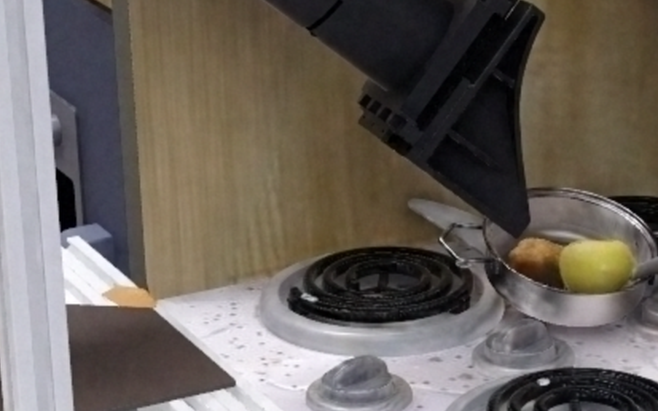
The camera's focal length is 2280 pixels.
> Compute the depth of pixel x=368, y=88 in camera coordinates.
It's 120 cm away.
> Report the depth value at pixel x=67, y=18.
Approximately 133 cm.
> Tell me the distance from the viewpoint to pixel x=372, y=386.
Roughly 114 cm.
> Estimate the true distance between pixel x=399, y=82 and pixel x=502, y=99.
About 6 cm, straight-line.
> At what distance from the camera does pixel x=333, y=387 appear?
114 cm from the camera.
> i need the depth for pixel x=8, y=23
Around 76 cm.
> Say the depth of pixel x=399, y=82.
116 cm or so.
